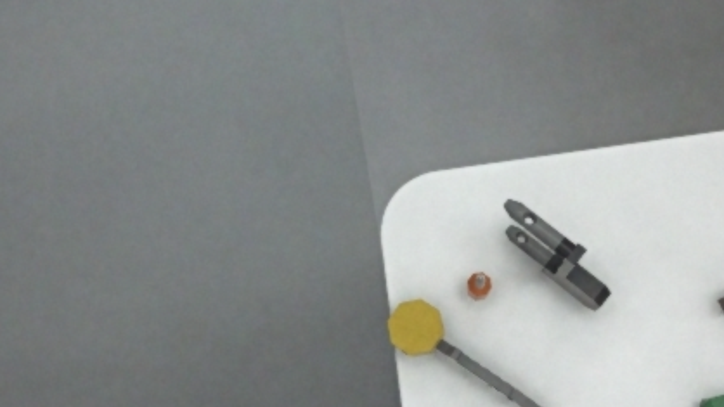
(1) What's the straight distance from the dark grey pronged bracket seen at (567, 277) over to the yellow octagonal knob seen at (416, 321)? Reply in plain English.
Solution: I'd say 0.08 m.
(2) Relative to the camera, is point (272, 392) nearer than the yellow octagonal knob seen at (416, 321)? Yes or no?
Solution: no
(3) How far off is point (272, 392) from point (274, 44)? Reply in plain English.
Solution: Looks like 0.56 m.
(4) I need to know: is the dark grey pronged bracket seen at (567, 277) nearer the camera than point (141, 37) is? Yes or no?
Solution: yes
